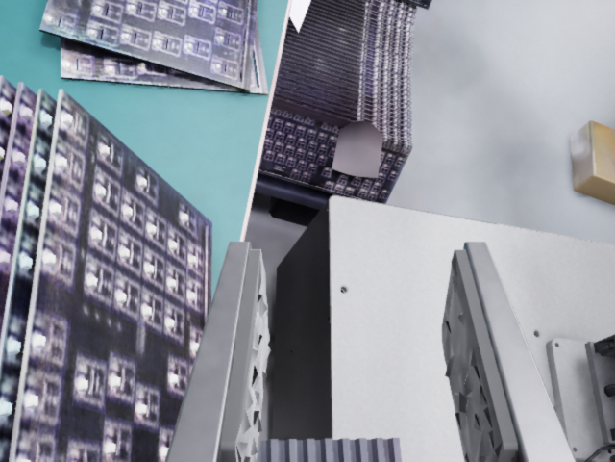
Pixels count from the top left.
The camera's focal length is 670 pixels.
depth of the paper slip at [365, 148] (cm)	109
straight-line distance the paper slip at [365, 148] to the point at [78, 90] (cm)	73
the point at [534, 159] observed depth (cm)	160
distance from the point at [322, 201] to the point at [126, 357] (cm)	93
more distant of the point at [78, 90] / the point at [122, 375]	point at [78, 90]
larger camera distance the point at [322, 201] or the point at [59, 131]	point at [322, 201]
